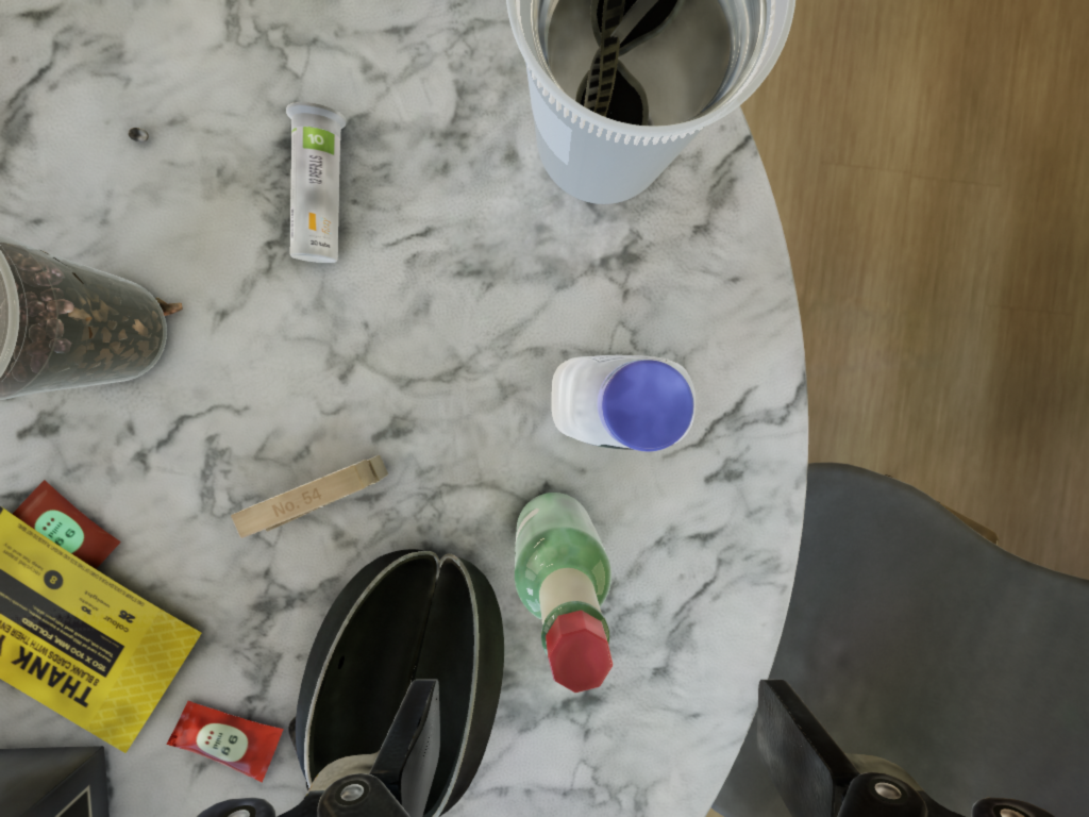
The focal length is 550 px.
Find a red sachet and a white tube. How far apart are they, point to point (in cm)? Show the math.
Red sachet: at (84, 546), depth ~ 35.2 cm
White tube: at (306, 117), depth ~ 32.1 cm
Difference across the image ~ 29.9 cm
Depth difference = 35.2 - 32.1 = 3.1 cm
Distance = sqrt(difference across the image**2 + depth difference**2) = sqrt(29.9**2 + 3.1**2) = 30.1 cm
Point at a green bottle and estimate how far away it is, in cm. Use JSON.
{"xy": [570, 580], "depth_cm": 23.6}
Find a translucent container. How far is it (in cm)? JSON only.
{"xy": [621, 155], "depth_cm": 26.4}
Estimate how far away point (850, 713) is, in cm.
70.9
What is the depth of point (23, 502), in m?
0.35
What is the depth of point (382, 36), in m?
0.35
